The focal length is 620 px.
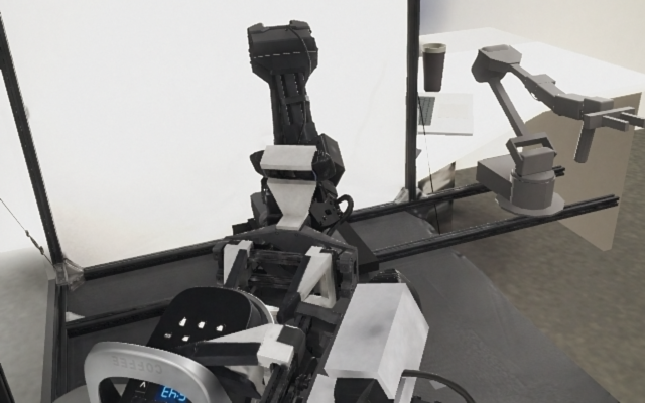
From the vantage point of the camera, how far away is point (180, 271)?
123.2 centimetres

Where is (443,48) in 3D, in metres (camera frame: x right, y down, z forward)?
(0.419, -0.527, 2.144)

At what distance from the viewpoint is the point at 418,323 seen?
31.4 centimetres

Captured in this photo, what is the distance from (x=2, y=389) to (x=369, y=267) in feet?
2.312

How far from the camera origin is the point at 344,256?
0.626 metres

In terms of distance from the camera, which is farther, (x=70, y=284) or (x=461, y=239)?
(x=461, y=239)

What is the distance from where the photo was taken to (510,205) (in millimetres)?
1374

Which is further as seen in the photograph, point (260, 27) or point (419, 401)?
point (260, 27)

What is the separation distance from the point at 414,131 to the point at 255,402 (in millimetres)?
951

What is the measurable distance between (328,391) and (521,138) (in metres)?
1.115

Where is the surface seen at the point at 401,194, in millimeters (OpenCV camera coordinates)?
(181, -15, 1421)

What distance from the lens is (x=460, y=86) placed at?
7.470 ft

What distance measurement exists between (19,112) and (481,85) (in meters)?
1.669

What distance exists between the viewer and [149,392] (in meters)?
0.455

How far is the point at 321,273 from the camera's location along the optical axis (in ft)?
1.998

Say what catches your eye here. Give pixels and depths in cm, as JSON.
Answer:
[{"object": "dark tumbler", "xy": [433, 76], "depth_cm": 218.2}]

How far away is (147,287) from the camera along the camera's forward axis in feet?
3.892

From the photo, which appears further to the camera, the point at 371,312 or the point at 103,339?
the point at 103,339
